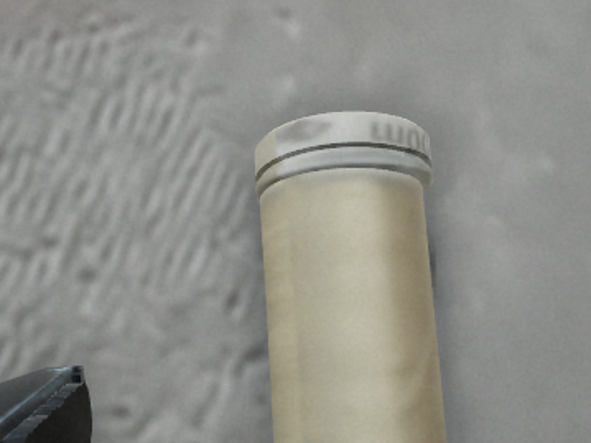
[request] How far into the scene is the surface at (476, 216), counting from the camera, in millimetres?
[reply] About 124 millimetres
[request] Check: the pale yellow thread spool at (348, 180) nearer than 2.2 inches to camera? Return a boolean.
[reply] False
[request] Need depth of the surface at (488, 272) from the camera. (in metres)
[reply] About 0.122 metres
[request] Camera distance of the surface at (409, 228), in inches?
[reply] About 4.1 inches
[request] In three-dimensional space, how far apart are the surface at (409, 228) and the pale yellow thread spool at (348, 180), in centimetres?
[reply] About 0.7 centimetres
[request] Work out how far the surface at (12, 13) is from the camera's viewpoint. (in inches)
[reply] About 5.0 inches
